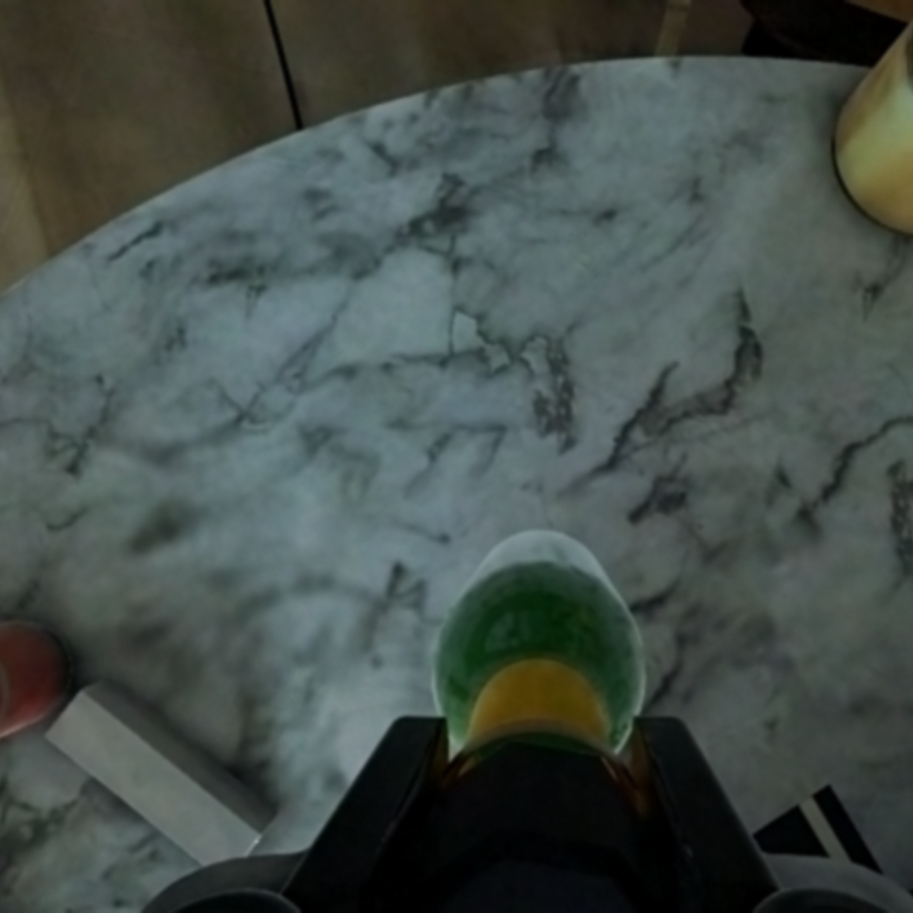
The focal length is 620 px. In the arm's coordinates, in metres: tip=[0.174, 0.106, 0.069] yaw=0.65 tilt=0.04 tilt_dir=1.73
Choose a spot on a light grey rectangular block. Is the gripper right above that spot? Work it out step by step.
Light grey rectangular block: pixel (115, 723)
Spot straight below the gripper: (534, 600)
Gap right in the image ≈ -0.170 m
Gap up in the image ≈ -0.054 m
Image right, in the arm's axes = (cos(yaw), sin(yaw)) = (cos(0.65), sin(0.65)) = (0.796, 0.605)
Image up, in the arm's axes = (-sin(yaw), cos(yaw)) = (-0.605, 0.796)
Move = gap right × image right + gap up × image up = -0.170 × (0.796, 0.605) + (-0.054) × (-0.605, 0.796) = (-0.103, -0.146) m
Goal = tip + move = (0.174, 0.106) + (-0.103, -0.146) = (0.071, -0.040) m
Length of the move = √((-0.103)² + (-0.146)²) = 0.179 m
Lined up (within 0.02 m)? 0.179 ≥ 0.02, so no
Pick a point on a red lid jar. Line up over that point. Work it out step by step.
Red lid jar: pixel (21, 649)
Spot straight below the gripper: (534, 600)
Gap right in the image ≈ -0.204 m
Gap up in the image ≈ -0.023 m
Image right, in the arm's axes = (cos(yaw), sin(yaw)) = (cos(0.65), sin(0.65)) = (0.796, 0.605)
Image up, in the arm's axes = (-sin(yaw), cos(yaw)) = (-0.605, 0.796)
Move = gap right × image right + gap up × image up = -0.204 × (0.796, 0.605) + (-0.023) × (-0.605, 0.796) = (-0.148, -0.142) m
Goal = tip + move = (0.174, 0.106) + (-0.148, -0.142) = (0.026, -0.036) m
Length of the move = √((-0.148)² + (-0.142)²) = 0.205 m
Lined up already (within 0.02 m)? 0.205 ≥ 0.02, so no
